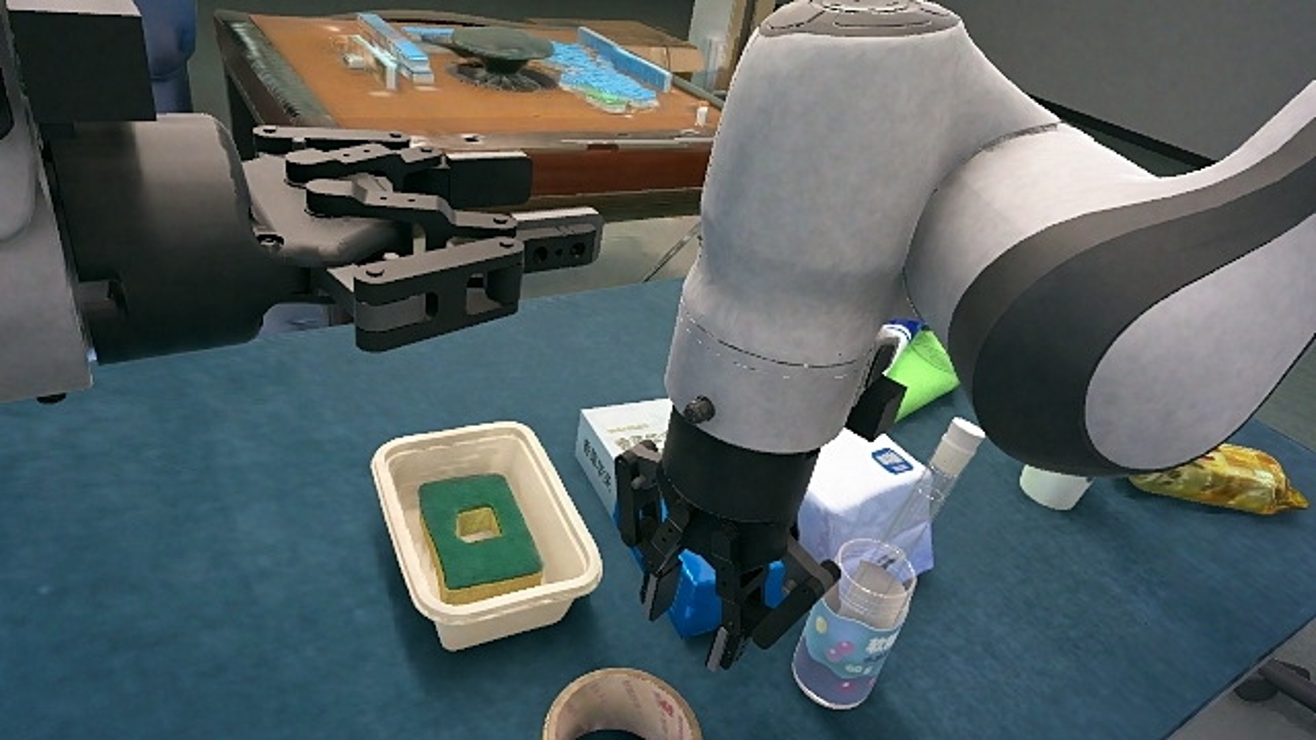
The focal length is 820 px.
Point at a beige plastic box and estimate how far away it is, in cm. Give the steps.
Pixel: (406, 471)
Edges: (396, 557), (569, 499)
Span in the image = √((569 - 396)² + (557 - 499)²) = 182 px
Real span ≈ 12.7 cm
Depth = focal length · real span / span in the image = 820 · 12.7 / 182 = 57.2 cm
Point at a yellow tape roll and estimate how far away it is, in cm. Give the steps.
Pixel: (648, 695)
Edges: (553, 704), (686, 704)
Span in the image = 686 - 553 = 133 px
Real span ≈ 7.8 cm
Depth = focal length · real span / span in the image = 820 · 7.8 / 133 = 48.1 cm
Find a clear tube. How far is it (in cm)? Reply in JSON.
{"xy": [911, 514], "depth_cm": 50.7}
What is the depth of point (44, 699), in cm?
47.8
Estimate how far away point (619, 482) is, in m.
0.460
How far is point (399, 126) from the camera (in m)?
1.423
